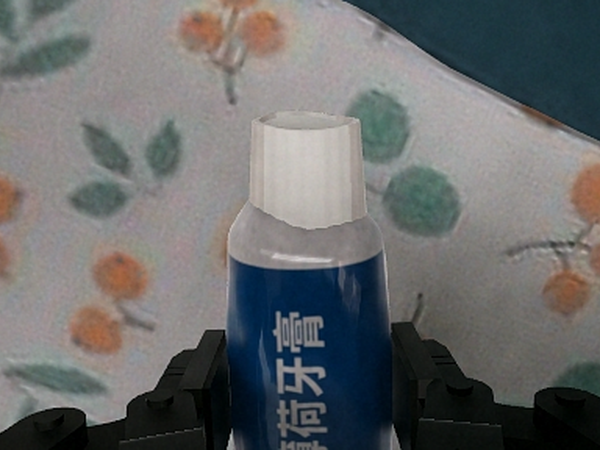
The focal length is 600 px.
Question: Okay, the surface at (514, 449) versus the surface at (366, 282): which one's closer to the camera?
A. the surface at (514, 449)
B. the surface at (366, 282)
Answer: A

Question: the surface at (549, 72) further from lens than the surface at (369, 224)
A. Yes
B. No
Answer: A

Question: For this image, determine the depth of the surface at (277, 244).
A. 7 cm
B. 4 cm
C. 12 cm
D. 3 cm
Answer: C

